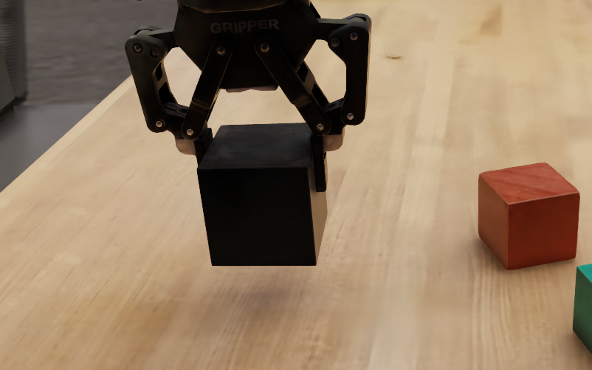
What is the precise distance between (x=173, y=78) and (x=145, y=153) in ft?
0.70

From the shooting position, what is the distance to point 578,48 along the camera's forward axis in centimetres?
93.6

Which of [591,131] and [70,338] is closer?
[70,338]

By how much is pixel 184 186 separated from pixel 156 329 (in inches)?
8.05

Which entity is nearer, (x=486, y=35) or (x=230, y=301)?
(x=230, y=301)

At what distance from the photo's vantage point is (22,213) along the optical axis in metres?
0.70

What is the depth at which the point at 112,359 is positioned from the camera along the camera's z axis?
0.51 meters

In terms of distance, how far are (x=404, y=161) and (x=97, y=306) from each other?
29.5cm

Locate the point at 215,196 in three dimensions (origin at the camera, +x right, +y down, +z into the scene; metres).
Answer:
(-0.047, 0.007, 0.490)

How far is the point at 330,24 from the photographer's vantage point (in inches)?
18.21

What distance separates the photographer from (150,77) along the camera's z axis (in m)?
0.48

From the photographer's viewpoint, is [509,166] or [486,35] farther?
[486,35]

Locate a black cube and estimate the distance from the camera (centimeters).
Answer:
(257, 213), 49.1 centimeters

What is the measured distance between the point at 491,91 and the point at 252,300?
410 millimetres

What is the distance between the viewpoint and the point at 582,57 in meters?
0.91

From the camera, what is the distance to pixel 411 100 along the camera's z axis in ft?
2.77

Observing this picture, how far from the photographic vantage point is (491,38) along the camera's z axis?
1.00 m

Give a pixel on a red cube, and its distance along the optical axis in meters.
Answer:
[519, 202], 0.530 meters

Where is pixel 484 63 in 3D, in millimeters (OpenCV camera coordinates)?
(208, -134, 920)
